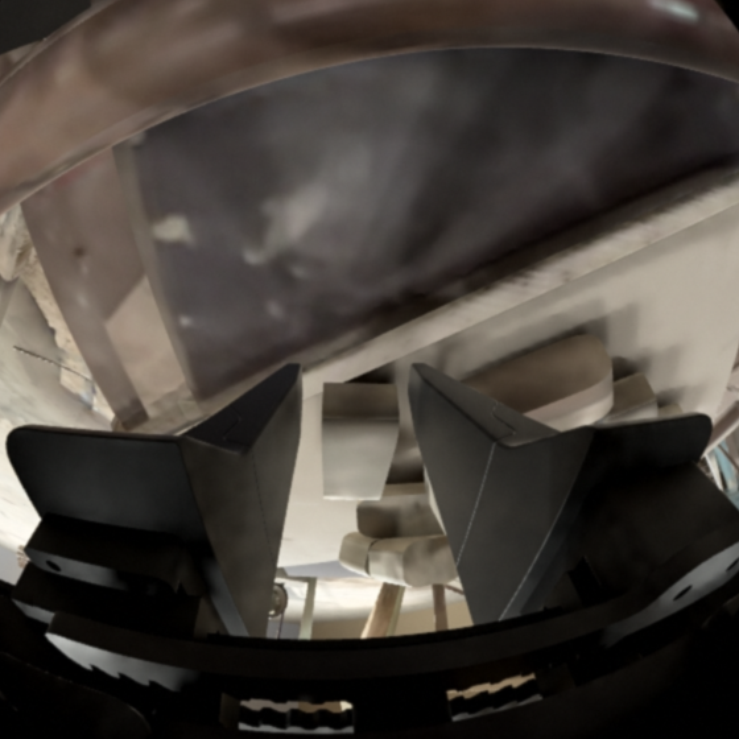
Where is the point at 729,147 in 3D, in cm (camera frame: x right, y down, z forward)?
(11.5, -6.9, 7.1)

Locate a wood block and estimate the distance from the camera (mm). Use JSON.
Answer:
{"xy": [430, 562], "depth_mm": 150}

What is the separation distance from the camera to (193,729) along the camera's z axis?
1.4cm

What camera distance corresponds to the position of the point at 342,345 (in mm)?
135

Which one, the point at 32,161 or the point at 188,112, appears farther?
the point at 188,112

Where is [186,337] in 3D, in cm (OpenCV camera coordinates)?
(-6.5, -1.1, 12.9)

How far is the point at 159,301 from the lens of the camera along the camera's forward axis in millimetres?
115

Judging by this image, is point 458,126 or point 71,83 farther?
point 458,126

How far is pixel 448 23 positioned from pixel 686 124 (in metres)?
0.086

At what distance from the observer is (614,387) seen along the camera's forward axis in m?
0.128

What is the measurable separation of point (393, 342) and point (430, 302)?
0.017 m

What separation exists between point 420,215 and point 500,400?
2.37 inches

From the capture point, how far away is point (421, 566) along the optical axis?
147mm

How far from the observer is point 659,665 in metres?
0.016

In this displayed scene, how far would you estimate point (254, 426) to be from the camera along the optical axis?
0.067 meters

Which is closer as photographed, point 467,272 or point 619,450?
point 619,450

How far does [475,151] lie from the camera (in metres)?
0.084

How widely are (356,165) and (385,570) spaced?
0.488 ft
